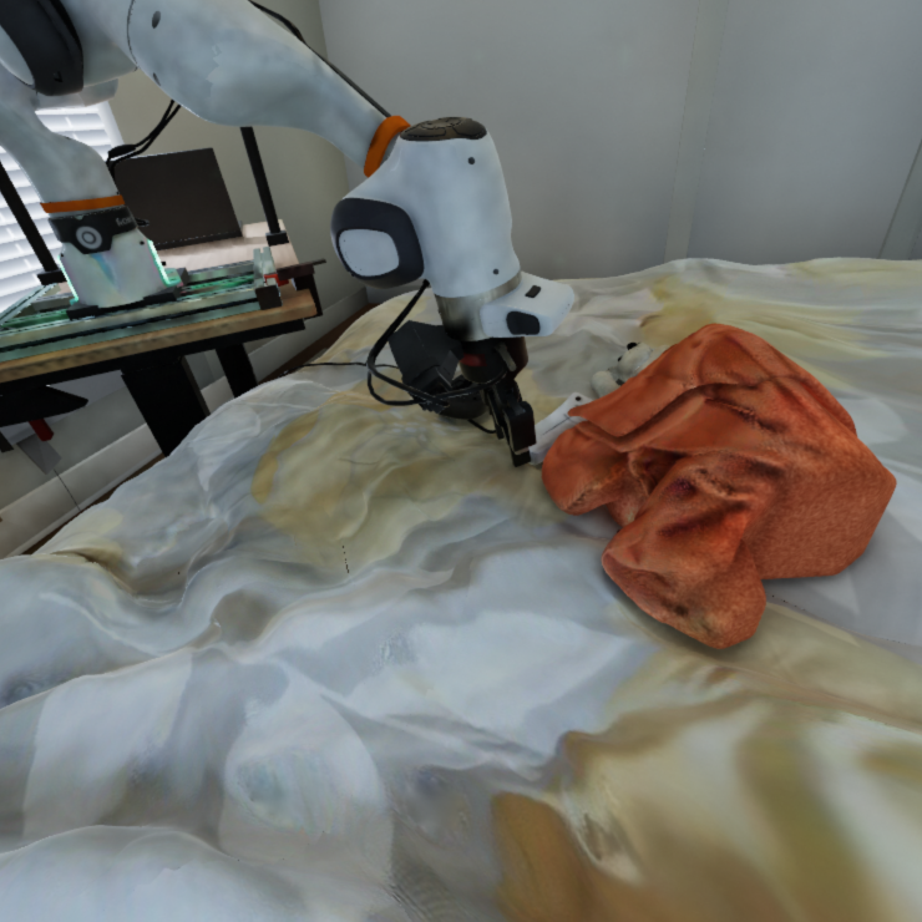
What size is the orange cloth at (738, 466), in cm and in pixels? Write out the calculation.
True size ≈ 24.7 cm
Edge pixels: (602, 565), (834, 397)
Apparent size = √((834 - 602)² + (565 - 397)²) = 286 px
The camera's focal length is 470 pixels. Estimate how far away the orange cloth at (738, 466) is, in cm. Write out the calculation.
Depth = focal length · true size / apparent size = 470 · 24.7 / 286 = 40.6 cm
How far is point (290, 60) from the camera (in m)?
0.444
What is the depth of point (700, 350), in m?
0.449
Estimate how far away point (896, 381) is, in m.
0.653
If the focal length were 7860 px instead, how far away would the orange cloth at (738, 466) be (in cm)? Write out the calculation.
Depth = focal length · true size / apparent size = 7860 · 24.7 / 286 = 678.8 cm
